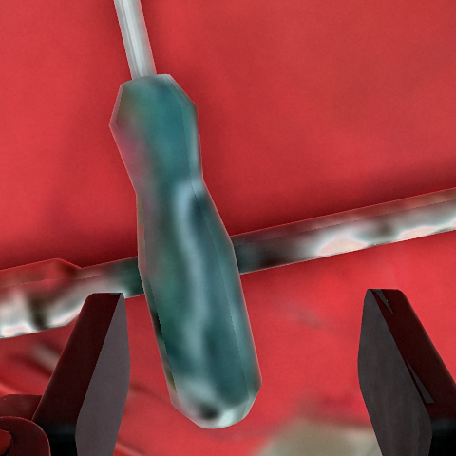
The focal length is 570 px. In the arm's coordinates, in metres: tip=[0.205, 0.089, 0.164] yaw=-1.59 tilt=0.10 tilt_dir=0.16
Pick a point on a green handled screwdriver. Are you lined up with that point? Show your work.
Green handled screwdriver: at (161, 157)
Going straight down, the gripper lands at: (241, 211)
Gap right in the picture ≈ -0.021 m
Gap up in the picture ≈ 0.026 m
Picture right, in the arm's axes = (cos(yaw), sin(yaw)) = (cos(-1.59), sin(-1.59)) = (-0.019, -1.000)
Picture up, in the arm's axes = (-sin(yaw), cos(yaw)) = (1.000, -0.019)
Move = gap right · picture right + gap up · picture up = -0.021 · (-0.019, -1.000) + 0.026 · (1.000, -0.019) = (0.026, 0.021) m
New position = tip + move = (0.205, 0.089) + (0.026, 0.021) = (0.231, 0.110) m
Distance to move = √(0.026² + 0.021²) = 0.033 m
Lined up (within 0.02 m)? 0.033 ≥ 0.02, so no
